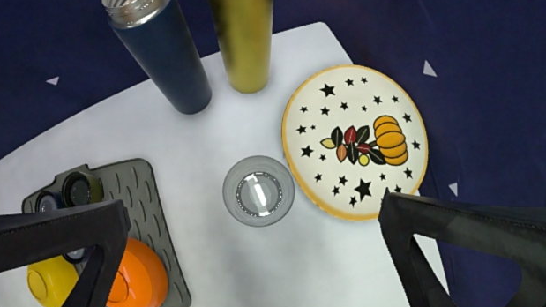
So is the cream star plate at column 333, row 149 left of the fingers, or right of them?
right
Along the approach direction, how far must the gripper still advance to reach the gold thermos at column 235, row 23 in millimetres?
162
Could you work out the full three-part move from my fingertips to the navy thermos at column 160, row 33 in millimetres? Positive means right and down and forward.
[-78, -80, 134]
Tell me whether the gold thermos at column 235, row 23 is left or right of the end effector.
left
Exercise: find the lateral displacement from the fingertips to the glass container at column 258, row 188. I need it in millimetres. Positive means right.
8
Let me know if the spot at pixel column 329, row 150 or the spot at pixel column 286, row 49 is nearer to the fingertips.
spot at pixel column 329, row 150
Please tell me if, in the camera image, the end effector must shift up or down to be aimed at the gold thermos at column 235, row 23.
up
